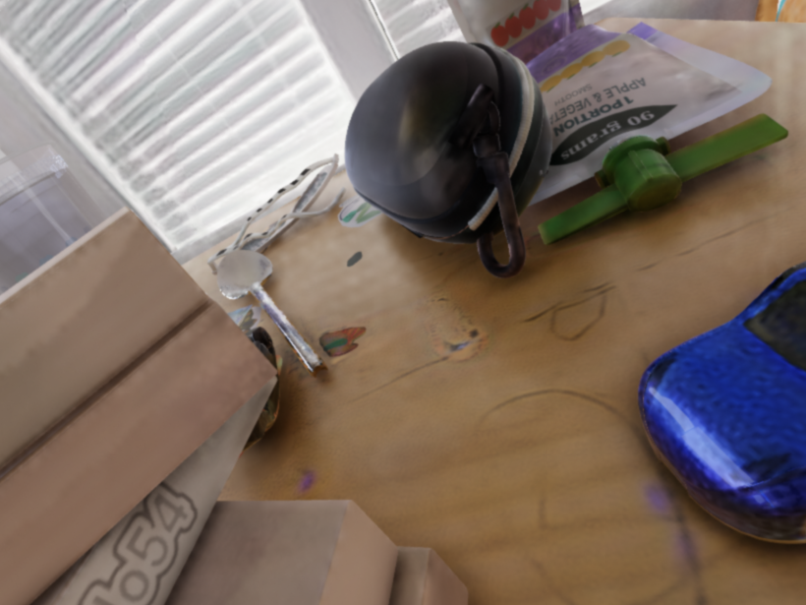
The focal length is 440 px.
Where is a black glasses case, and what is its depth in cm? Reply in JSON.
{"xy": [482, 125], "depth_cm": 13.2}
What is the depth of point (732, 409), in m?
0.068
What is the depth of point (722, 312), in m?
0.099
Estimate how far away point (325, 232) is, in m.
0.290
